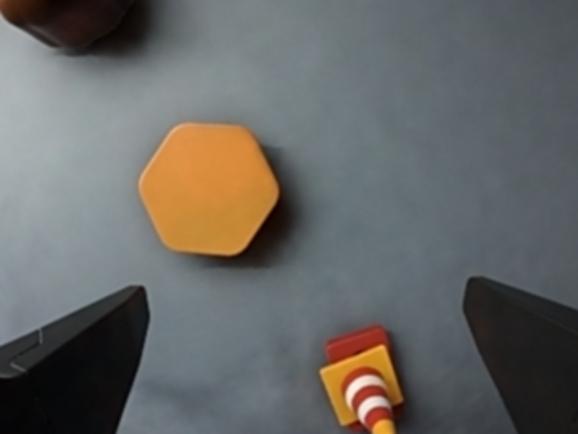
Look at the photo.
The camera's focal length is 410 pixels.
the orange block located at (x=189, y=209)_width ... 2 inches
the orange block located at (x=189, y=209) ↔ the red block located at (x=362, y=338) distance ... 3 inches
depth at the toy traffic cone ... 6 inches
